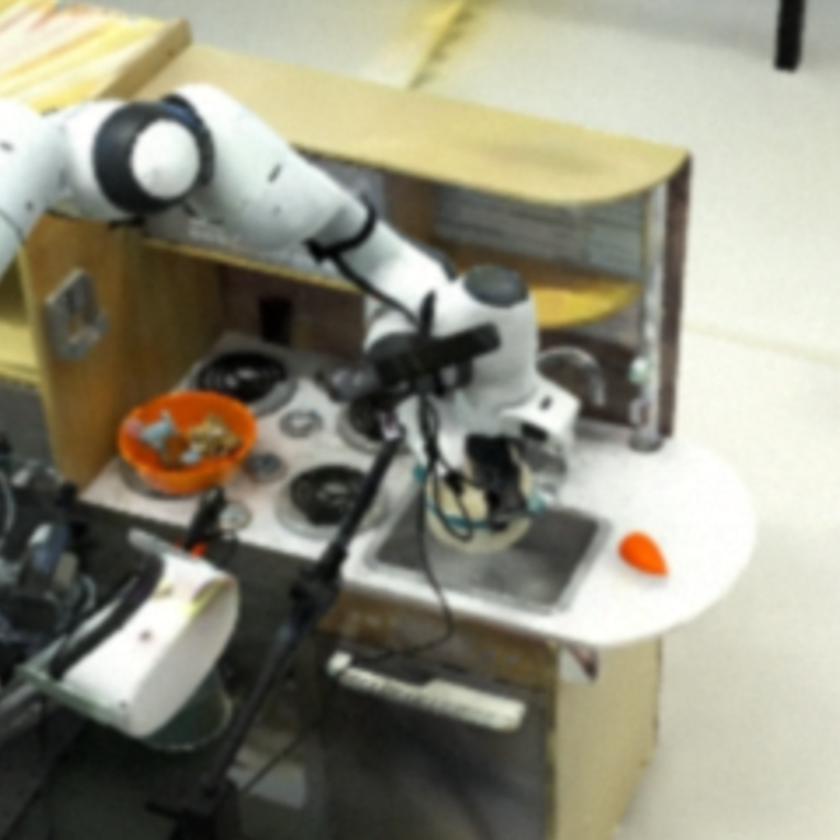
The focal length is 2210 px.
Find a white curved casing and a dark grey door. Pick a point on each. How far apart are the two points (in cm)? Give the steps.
White curved casing: at (162, 617), depth ≈ 204.1 cm
Dark grey door: at (425, 726), depth ≈ 265.0 cm
Gap in the image plane ≈ 23.4 cm
Depth gap = 265.0 − 204.1 = 60.9 cm
Distance = √(gap in the image plane² + depth gap²) = √(23.4² + 60.9²) = 65.2 cm
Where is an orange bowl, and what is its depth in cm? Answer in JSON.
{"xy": [236, 414], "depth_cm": 266.8}
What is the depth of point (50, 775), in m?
2.090
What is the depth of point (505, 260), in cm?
261.2
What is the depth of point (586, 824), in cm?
282.8
